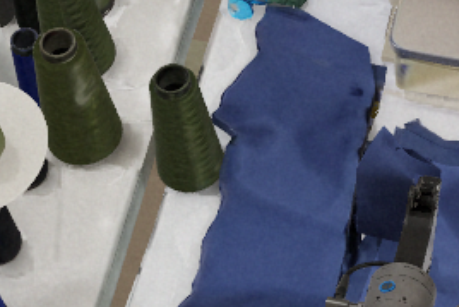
- How wide does the hand have to open to take the olive green thread cone at [197, 139] in feet?
- 0.2ft
- Let me know the depth of the olive thread cone at [88, 129]. (in feet)
- 6.1ft
- please estimate depth for the olive green thread cone at [197, 139]
(in feet)
- 6.1ft
